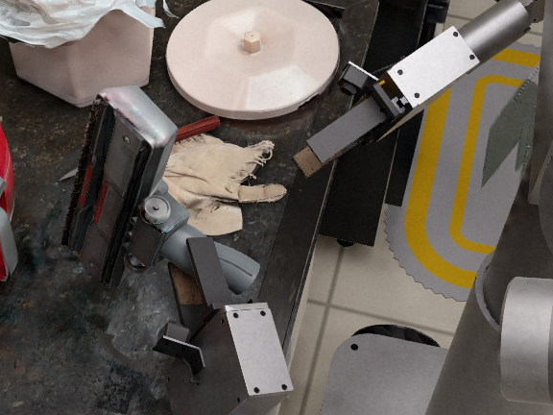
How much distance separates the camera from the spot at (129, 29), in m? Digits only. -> 1.36
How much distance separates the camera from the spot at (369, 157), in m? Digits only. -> 2.08
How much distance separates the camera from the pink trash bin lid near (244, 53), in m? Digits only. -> 1.46
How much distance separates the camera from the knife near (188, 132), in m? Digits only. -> 1.40
